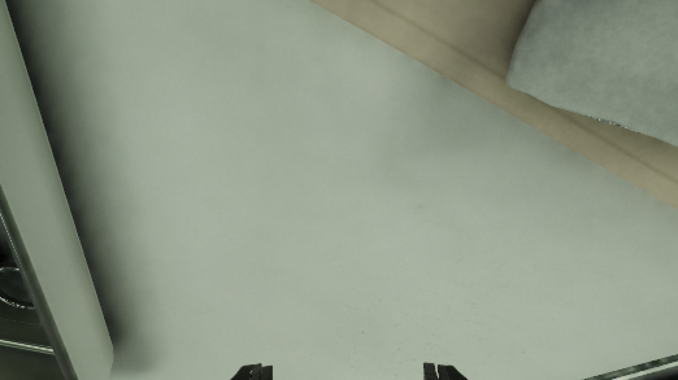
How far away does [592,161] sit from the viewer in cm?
19.3

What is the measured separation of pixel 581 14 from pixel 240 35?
0.088m

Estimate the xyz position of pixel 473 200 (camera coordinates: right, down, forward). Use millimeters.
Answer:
(42, 3, 214)

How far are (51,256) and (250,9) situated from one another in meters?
0.108

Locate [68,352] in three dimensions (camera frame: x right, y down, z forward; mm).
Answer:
(-96, 58, 245)

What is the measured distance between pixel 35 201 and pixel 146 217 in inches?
1.64

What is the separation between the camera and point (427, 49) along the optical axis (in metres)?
0.179

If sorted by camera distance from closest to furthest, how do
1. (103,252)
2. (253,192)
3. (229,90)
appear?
1. (229,90)
2. (253,192)
3. (103,252)

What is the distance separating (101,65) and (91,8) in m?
0.018

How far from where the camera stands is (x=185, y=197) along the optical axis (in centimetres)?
23.6

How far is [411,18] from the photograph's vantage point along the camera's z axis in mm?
174

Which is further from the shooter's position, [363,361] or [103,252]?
[363,361]

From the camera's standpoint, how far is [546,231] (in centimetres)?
21.8

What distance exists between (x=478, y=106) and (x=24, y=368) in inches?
9.53

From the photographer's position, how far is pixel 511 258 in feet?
0.750

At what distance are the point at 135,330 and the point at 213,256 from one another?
69 mm

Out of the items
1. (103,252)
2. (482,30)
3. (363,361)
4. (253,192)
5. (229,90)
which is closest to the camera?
(482,30)

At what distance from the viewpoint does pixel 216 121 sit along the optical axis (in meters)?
0.210

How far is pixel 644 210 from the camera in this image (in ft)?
0.673

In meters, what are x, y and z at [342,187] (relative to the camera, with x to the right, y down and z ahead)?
(0.001, -0.001, 0.220)

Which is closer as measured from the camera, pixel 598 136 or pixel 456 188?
pixel 598 136

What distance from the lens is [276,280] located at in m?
0.258
